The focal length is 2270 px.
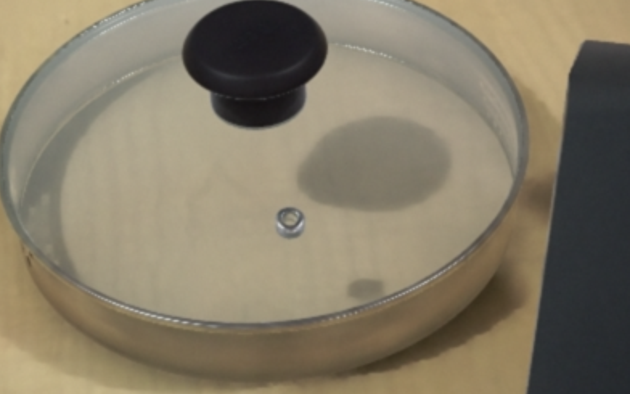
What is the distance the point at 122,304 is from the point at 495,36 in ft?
0.787

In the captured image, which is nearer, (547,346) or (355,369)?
(547,346)

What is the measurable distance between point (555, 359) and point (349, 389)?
16.55 inches

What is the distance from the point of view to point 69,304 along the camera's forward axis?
33.13 inches

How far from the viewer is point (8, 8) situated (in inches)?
39.31

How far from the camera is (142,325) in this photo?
81.9cm

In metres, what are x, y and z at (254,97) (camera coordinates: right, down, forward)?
(-0.022, -0.036, 0.827)

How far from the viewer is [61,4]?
3.278 feet

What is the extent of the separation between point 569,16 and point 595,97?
22.52 inches

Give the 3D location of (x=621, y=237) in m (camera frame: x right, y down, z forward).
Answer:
(0.055, 0.007, 0.405)

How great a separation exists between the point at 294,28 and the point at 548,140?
5.17 inches

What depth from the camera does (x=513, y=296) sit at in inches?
33.57

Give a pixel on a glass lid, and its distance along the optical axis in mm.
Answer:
(108, 148), 853 mm

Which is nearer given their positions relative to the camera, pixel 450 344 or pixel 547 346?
pixel 547 346

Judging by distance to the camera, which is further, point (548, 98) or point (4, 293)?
point (548, 98)

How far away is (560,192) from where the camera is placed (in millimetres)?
408

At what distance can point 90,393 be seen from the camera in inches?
32.53

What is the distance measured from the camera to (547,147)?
2.999 ft
